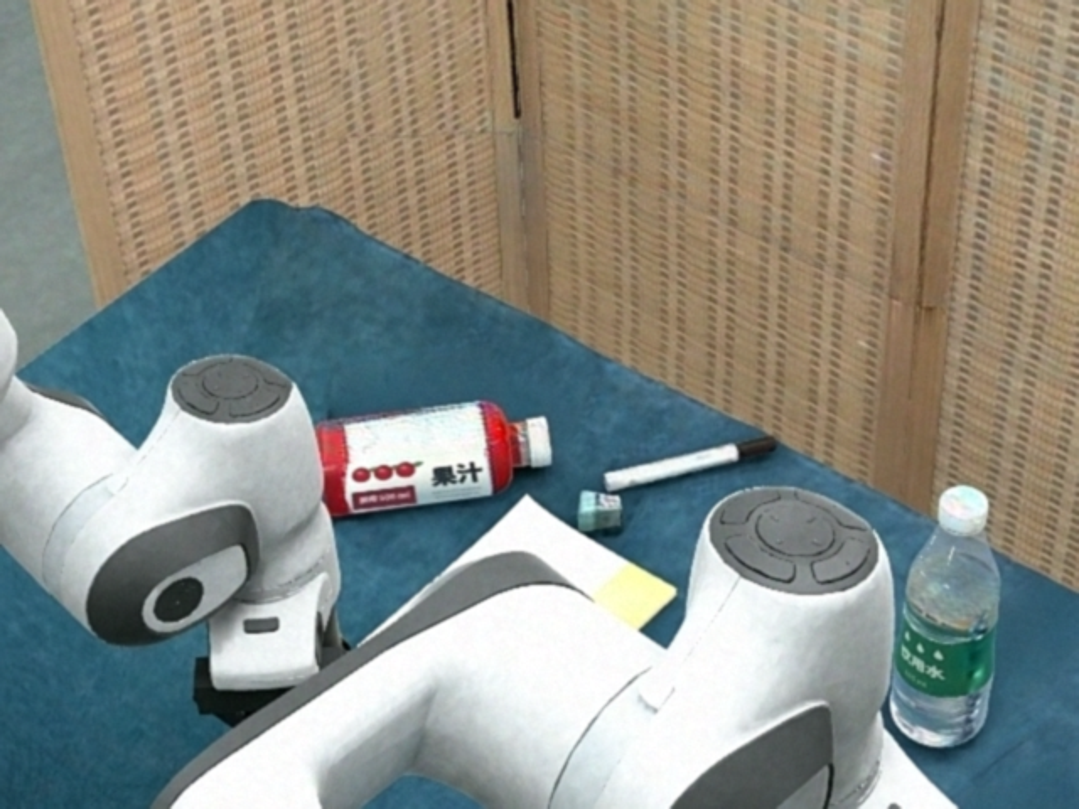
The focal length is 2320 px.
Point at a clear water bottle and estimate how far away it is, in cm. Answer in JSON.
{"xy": [941, 616], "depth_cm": 154.5}
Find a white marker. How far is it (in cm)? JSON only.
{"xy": [675, 466], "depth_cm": 184.2}
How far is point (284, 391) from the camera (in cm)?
134.8
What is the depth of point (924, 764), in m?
1.637
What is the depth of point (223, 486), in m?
1.332
